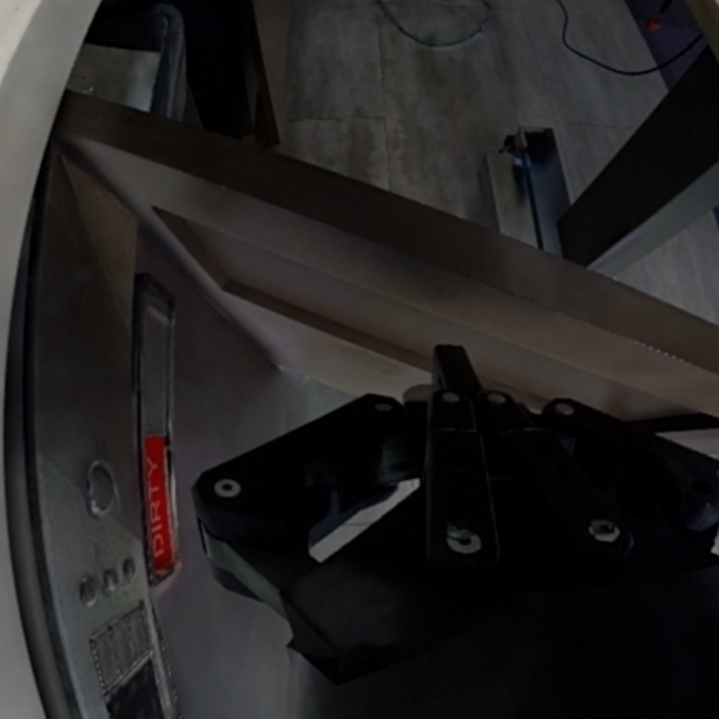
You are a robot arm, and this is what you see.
How much distance separates the camera from the spot at pixel [140, 323] in cm?
about 24.5 cm

Measure the spot at pixel [498, 450] to the spot at pixel [114, 23], straight line. Use cm.
about 72.9 cm

am i right that the spot at pixel [114, 23] is further from camera than the spot at pixel [483, 46]
Write 1 for yes and 0 for no.
0

With the spot at pixel [301, 549] as zero, what's the depth of the spot at pixel [59, 532] in cm?
about 6.4 cm

Estimate the camera's range to the spot at pixel [498, 450]. Use cm.
about 10.9 cm

In three-dimensional space, how far apart are the spot at pixel [59, 532] and the spot at pixel [621, 278] in cm?
about 115.7 cm

How far into the scene is the spot at pixel [621, 278], counting from the camera in cm?
about 101.1 cm

Can you measure the spot at pixel [140, 323] to the spot at pixel [301, 549] in cm?
about 19.8 cm

